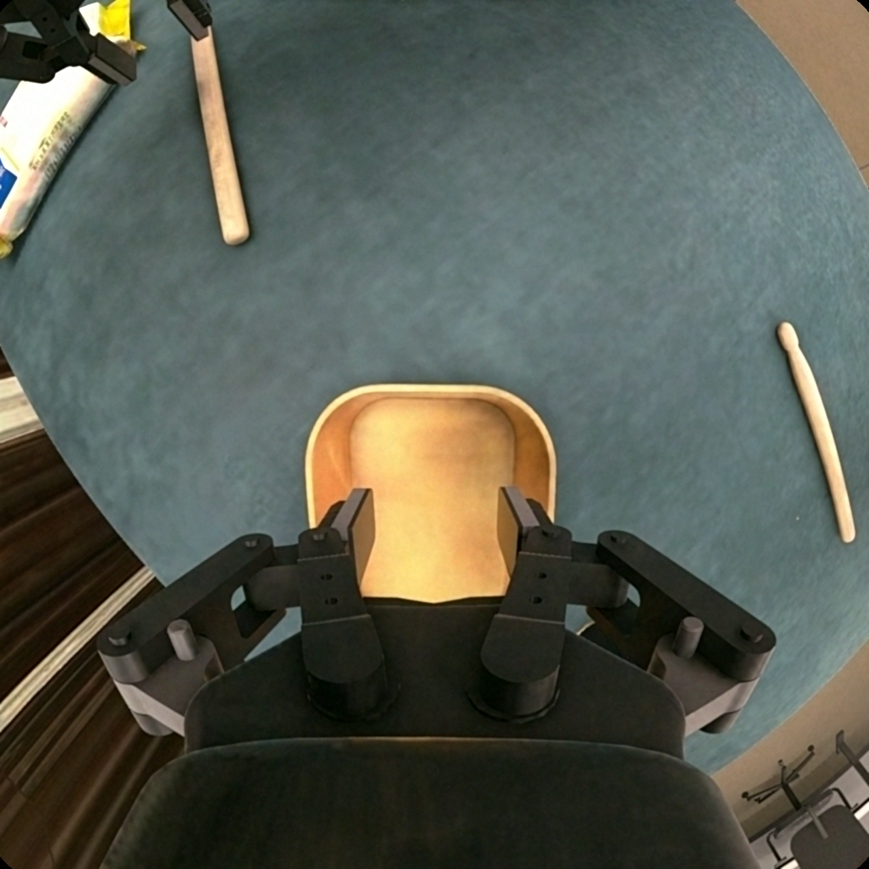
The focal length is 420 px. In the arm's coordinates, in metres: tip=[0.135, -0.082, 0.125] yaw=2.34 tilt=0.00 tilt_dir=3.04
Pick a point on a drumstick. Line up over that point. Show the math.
Drumstick: pixel (783, 330)
Where the gripper would land: (436, 453)
Offset right in the picture ≈ 0.239 m
Offset up in the picture ≈ 0.082 m
Picture right, in the arm's axes = (cos(yaw), sin(yaw)) = (cos(2.34), sin(2.34)) = (-0.696, 0.718)
Picture up, in the arm's axes = (-sin(yaw), cos(yaw)) = (-0.718, -0.696)
Move = offset right * picture right + offset up * picture up = 0.239 * (-0.696, 0.718) + 0.082 * (-0.718, -0.696) = (-0.225, 0.115) m
Target = tip + move = (0.135, -0.082) + (-0.225, 0.115) = (-0.090, 0.033) m
Distance to move = sqrt((-0.225)^2 + 0.115^2) = 0.253 m
Lined up to begin with (within 0.02 m)? 0.253 >= 0.02, so no
